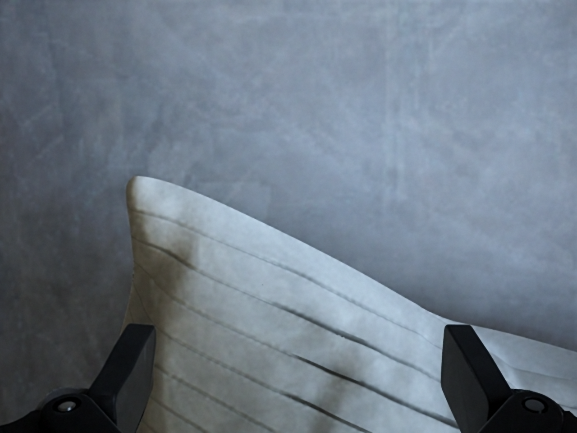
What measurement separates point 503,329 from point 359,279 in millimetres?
160

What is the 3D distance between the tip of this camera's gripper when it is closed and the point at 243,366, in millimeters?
25

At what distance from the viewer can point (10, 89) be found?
0.980ft

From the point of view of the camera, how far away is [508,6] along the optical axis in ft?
0.94

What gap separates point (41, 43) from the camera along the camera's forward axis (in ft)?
0.95

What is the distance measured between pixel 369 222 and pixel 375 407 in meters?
0.14

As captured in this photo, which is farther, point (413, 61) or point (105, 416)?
point (413, 61)

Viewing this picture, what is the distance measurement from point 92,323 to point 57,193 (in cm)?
7.8

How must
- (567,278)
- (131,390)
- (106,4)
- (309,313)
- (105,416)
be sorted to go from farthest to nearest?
1. (567,278)
2. (106,4)
3. (309,313)
4. (131,390)
5. (105,416)

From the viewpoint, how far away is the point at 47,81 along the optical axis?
294 millimetres

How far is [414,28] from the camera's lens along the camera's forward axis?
285 mm

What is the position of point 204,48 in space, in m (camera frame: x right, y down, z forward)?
(-0.041, -0.081, 0.285)

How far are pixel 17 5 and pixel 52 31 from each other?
0.02m

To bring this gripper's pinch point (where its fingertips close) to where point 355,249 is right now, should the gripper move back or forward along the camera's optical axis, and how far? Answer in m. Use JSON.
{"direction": "forward", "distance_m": 0.134}

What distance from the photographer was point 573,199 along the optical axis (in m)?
0.32

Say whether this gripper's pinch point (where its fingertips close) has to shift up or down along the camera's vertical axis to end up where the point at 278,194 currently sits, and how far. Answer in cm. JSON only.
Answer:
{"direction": "up", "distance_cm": 4.8}

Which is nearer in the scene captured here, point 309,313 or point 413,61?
point 309,313

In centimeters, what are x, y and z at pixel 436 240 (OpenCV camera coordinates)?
(8.0, 1.3, 32.0)

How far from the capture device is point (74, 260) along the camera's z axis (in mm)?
325

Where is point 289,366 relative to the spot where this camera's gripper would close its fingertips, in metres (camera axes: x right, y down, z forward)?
(-0.003, 0.013, 0.009)

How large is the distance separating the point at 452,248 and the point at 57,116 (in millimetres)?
218

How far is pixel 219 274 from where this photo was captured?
201 millimetres

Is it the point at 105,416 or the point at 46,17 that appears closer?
the point at 105,416

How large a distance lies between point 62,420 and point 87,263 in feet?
0.70

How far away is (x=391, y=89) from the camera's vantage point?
0.29 m

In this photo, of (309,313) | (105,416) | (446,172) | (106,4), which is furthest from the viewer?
(446,172)

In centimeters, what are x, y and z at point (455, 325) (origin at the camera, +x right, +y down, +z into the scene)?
(4.7, 3.1, 16.6)
